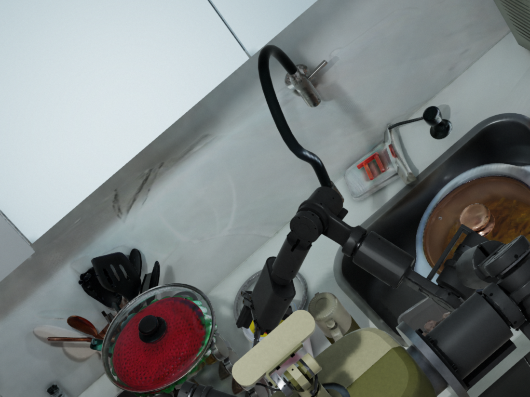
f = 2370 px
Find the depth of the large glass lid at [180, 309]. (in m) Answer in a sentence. The large glass lid at [180, 309] sits about 4.42 m away.
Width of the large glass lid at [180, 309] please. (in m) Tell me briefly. Maybe 0.24 m.
